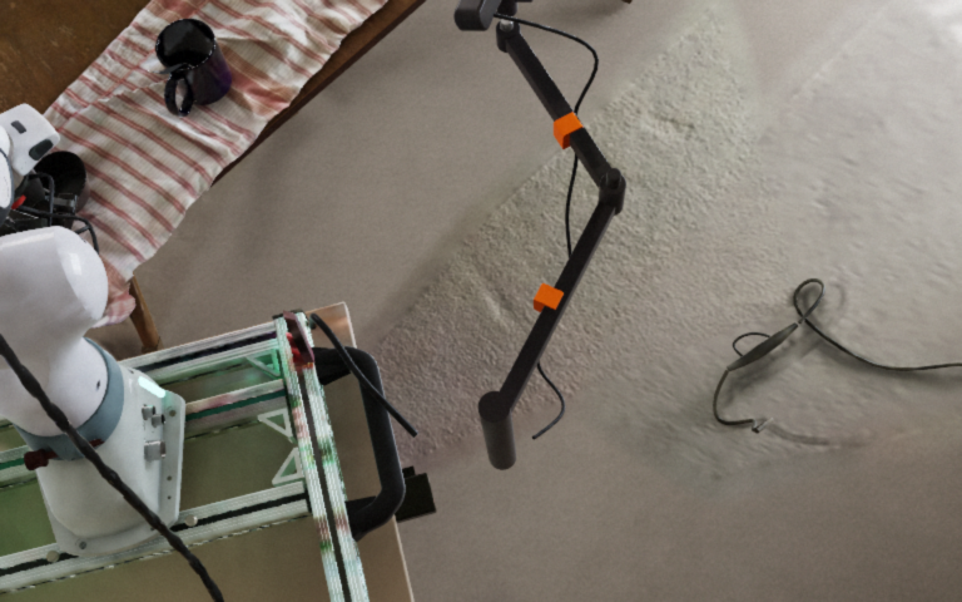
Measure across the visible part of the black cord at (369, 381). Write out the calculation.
Actual size: about 19.5 cm
Edges: (309, 316), (417, 433)
Apparent size = sqrt((417 - 309)^2 + (433 - 316)^2) = 159 px
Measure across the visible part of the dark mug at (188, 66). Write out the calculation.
Actual size: about 12.1 cm
Edges: (169, 24), (206, 105)
Apparent size = sqrt((206 - 169)^2 + (105 - 24)^2) = 89 px
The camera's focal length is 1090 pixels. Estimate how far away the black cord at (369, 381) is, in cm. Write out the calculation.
Distance = focal length * actual size / apparent size = 1090 * 19.5 / 159 = 133.7 cm
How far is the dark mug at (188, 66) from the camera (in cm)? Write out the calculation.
Distance = focal length * actual size / apparent size = 1090 * 12.1 / 89 = 148.2 cm
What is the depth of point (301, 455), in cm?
128.2
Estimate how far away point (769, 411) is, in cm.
216.5
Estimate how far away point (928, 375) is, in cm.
217.2
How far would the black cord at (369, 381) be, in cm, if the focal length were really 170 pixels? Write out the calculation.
Distance = focal length * actual size / apparent size = 170 * 19.5 / 159 = 20.8 cm
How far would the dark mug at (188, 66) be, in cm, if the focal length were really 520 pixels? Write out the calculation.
Distance = focal length * actual size / apparent size = 520 * 12.1 / 89 = 70.7 cm
